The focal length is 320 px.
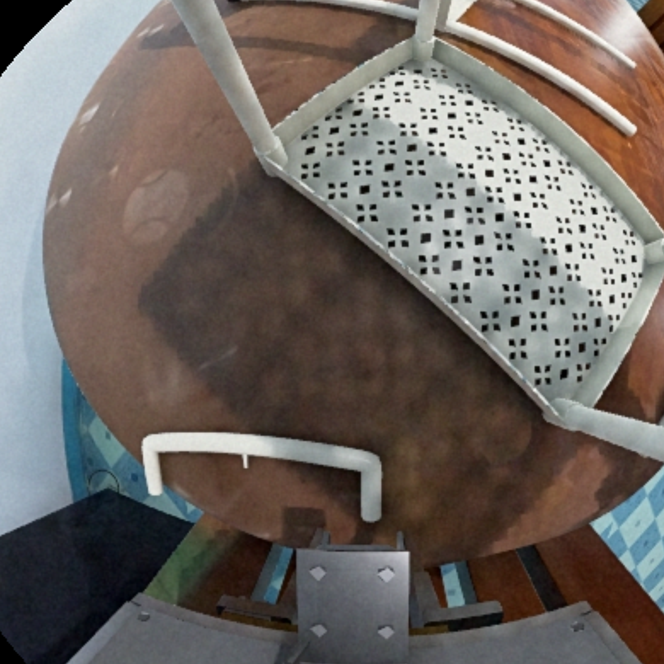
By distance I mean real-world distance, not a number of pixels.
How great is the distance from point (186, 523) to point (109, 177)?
1236mm

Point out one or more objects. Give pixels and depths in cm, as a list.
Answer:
- white handle (252, 445): 20.6 cm

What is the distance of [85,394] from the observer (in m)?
0.243

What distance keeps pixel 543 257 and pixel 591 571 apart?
273mm

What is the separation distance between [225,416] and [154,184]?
21.7 centimetres

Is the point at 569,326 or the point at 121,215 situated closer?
the point at 569,326

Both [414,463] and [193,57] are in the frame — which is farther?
[193,57]

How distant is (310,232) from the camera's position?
0.223 metres

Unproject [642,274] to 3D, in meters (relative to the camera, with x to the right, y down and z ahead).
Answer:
(0.263, -0.057, 0.179)

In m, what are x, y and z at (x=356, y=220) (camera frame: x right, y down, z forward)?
(0.016, -0.077, 0.211)

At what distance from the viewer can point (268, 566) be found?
0.738 ft

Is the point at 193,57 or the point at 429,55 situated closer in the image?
the point at 429,55

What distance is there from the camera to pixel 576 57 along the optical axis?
20.4 centimetres

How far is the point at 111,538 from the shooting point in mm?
769

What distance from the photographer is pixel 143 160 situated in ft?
0.825

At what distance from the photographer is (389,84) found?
21.7 centimetres

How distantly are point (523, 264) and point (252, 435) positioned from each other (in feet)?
0.759

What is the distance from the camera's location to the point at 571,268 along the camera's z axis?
0.189 m
